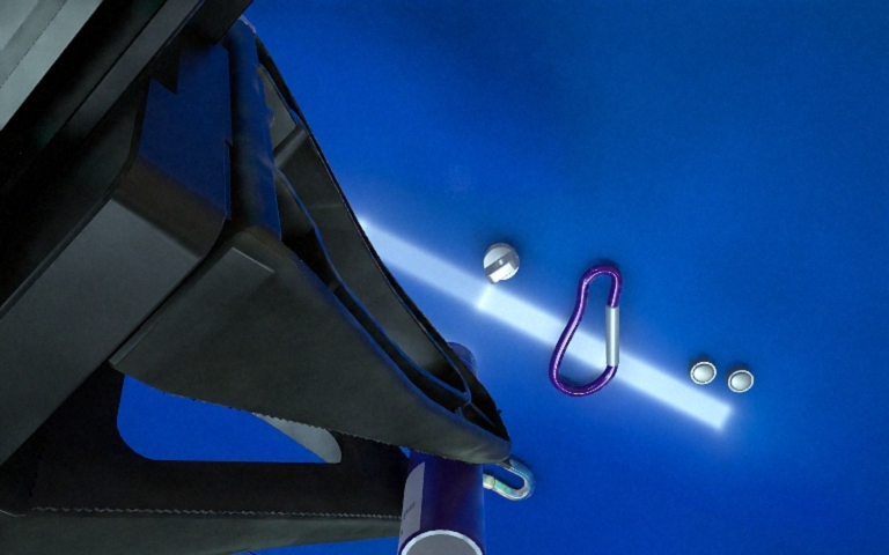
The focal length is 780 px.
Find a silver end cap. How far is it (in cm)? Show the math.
Location: (500, 268)
Endpoints: (483, 267), (518, 255)
Size in the image = sqrt((518 - 483)^2 + (267 - 255)^2) = 37 px
True size ≈ 1.1 cm
Depth = focal length * true size / size in the image = 780 * 1.1 / 37 = 23.2 cm
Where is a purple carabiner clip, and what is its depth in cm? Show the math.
Location: (589, 272)
Endpoints: (568, 322), (619, 340)
Size in the image = sqrt((619 - 568)^2 + (340 - 322)^2) = 54 px
True size ≈ 1.8 cm
Depth = focal length * true size / size in the image = 780 * 1.8 / 54 = 26.0 cm
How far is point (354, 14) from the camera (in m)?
0.218
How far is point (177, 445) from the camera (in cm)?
27.4
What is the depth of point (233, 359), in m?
0.075
